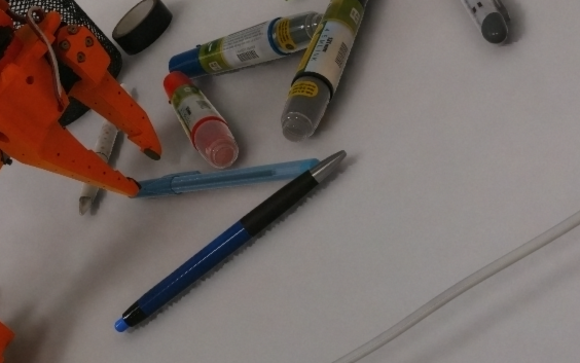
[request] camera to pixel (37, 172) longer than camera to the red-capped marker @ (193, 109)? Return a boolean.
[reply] true
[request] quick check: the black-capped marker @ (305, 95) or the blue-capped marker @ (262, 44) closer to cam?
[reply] the black-capped marker
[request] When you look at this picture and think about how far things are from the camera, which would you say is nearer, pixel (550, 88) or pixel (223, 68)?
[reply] pixel (550, 88)
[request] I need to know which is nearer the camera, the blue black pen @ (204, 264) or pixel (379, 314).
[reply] pixel (379, 314)
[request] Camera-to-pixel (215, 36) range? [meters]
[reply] 0.620 m
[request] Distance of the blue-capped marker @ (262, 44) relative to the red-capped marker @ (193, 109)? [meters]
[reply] 0.056 m
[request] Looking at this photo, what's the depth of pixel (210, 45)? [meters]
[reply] 0.556 m
